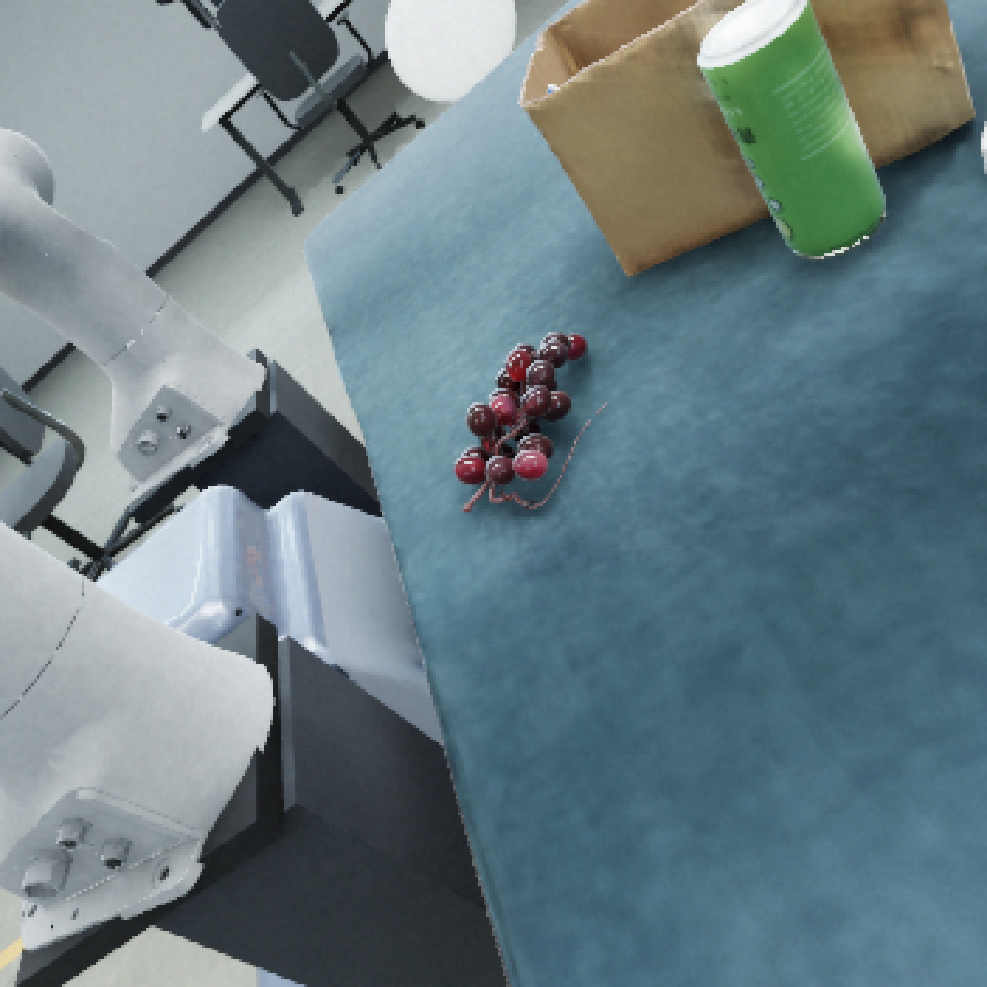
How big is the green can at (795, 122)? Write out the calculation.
Physical span ≈ 15.0 cm
Edge pixels: (741, 6), (854, 247)
Span in the image = √((854 − 741)² + (247 − 6)²) = 266 px
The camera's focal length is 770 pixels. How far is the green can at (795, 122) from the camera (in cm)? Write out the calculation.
Distance = focal length × physical span / span in the image = 770 × 15.0 / 266 = 43.4 cm
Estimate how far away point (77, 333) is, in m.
0.812
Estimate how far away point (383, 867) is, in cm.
50.4
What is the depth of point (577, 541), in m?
0.445
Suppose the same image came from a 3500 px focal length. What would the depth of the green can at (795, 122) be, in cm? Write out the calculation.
Distance = focal length × physical span / span in the image = 3500 × 15.0 / 266 = 197.4 cm
